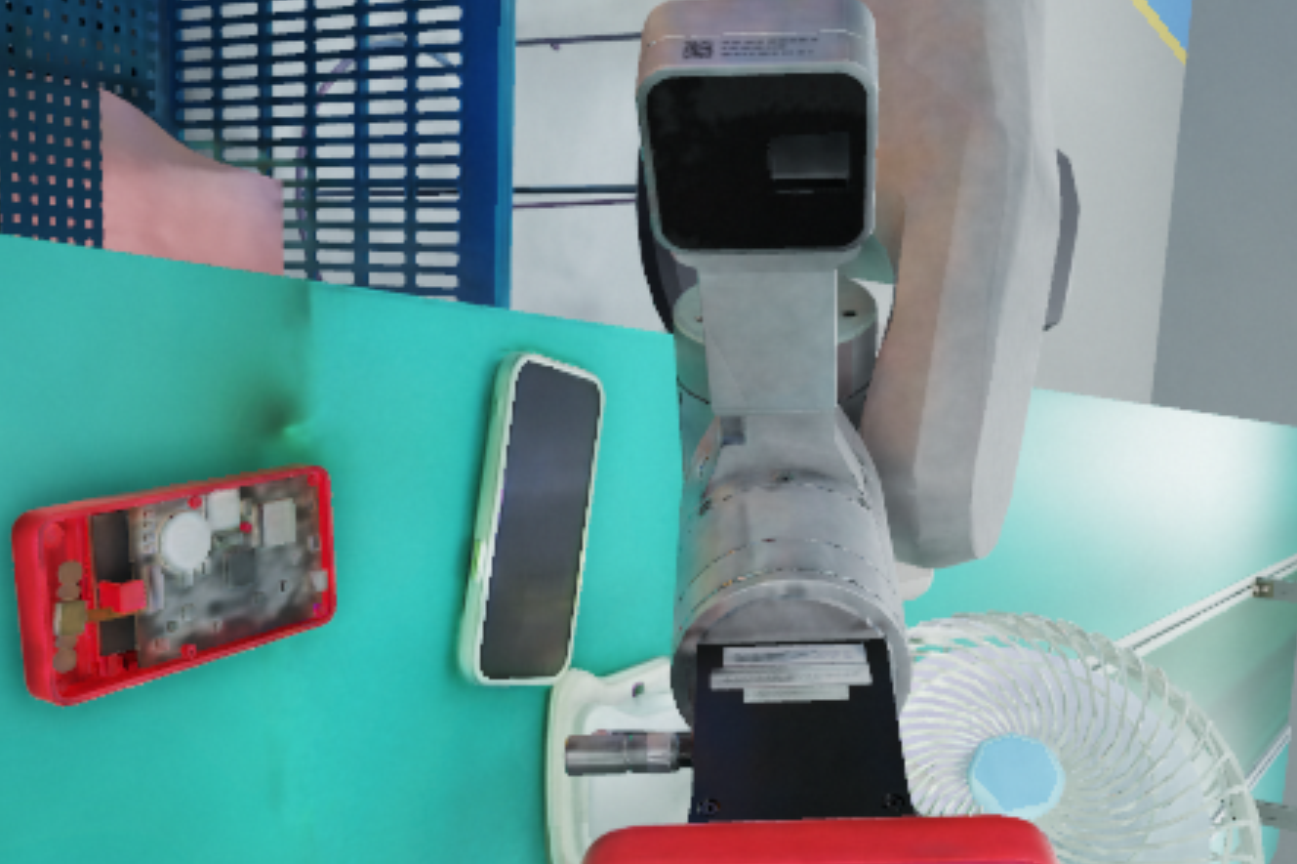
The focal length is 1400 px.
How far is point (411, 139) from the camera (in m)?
1.188
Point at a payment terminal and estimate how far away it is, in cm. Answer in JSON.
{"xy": [109, 619], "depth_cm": 45.5}
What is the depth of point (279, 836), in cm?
54.9
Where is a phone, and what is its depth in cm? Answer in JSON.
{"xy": [546, 531], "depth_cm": 66.1}
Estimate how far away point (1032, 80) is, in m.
0.400
